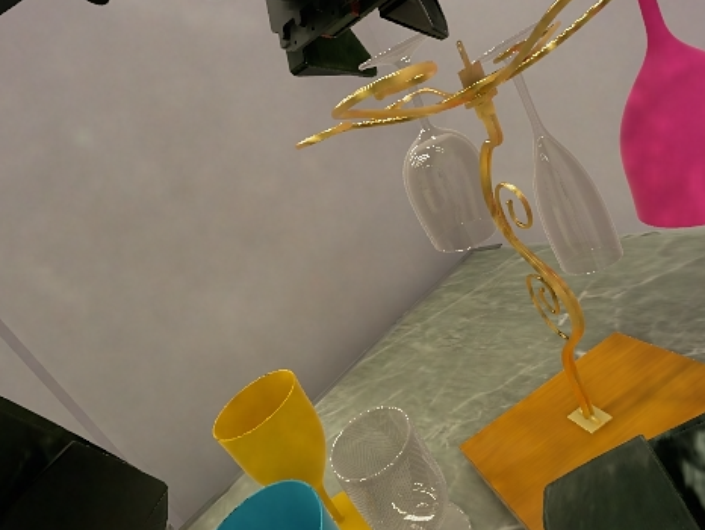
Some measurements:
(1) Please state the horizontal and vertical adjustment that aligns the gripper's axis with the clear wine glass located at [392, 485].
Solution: 1.0 inches right and 4.4 inches down
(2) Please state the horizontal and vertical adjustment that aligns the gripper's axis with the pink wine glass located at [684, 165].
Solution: 8.0 inches right and 4.0 inches up
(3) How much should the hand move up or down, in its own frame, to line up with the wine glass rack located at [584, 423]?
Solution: 4.0 inches down
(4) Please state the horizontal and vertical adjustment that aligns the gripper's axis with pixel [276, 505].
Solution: 2.0 inches left and 4.3 inches down
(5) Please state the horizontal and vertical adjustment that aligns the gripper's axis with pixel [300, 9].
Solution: 1.4 inches left and 7.9 inches up
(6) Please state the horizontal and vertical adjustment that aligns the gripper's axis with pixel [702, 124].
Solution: 8.0 inches right and 4.8 inches up
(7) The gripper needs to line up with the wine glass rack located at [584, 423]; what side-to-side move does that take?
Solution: 7.8 inches right
